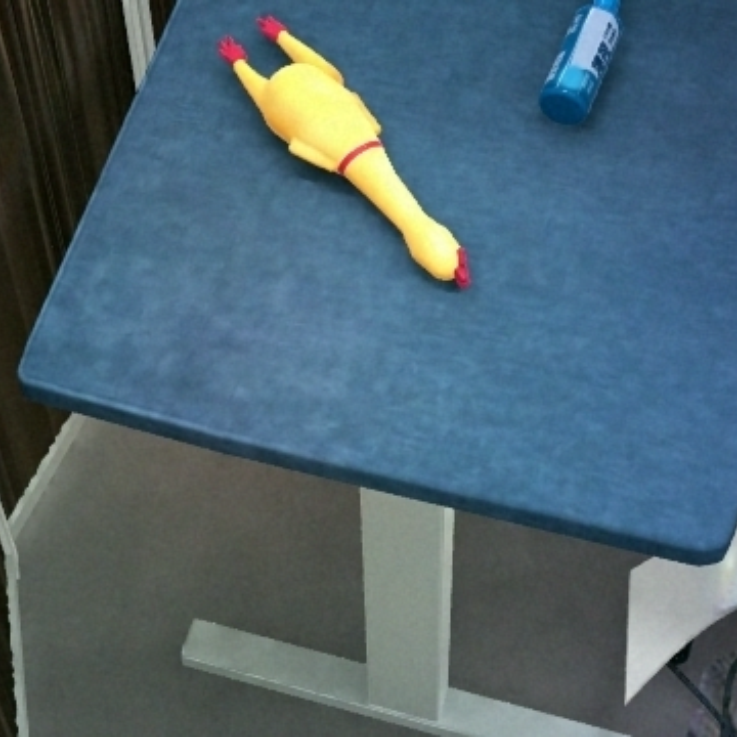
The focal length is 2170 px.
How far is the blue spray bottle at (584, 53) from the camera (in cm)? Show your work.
Actual span: about 11.2 cm
Opposite edges: (556, 122), (604, 8)
Span in the image = sqrt((604 - 556)^2 + (122 - 8)^2) = 124 px
Depth = focal length * actual span / span in the image = 2170 * 11.2 / 124 = 196.0 cm
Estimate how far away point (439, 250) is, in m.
1.787
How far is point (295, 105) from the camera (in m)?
1.844
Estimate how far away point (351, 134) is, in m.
1.831
